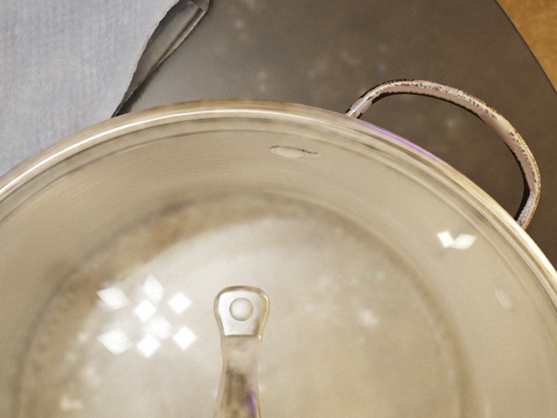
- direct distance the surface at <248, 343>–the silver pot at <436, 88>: 123 mm.
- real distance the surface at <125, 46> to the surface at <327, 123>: 151 mm.
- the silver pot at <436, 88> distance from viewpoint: 219 mm.
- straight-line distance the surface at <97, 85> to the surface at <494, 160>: 214 mm.
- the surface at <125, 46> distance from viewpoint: 298 mm.
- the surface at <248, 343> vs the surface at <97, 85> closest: The surface at <248, 343>.
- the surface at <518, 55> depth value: 326 mm.
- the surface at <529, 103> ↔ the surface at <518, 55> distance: 27 mm.
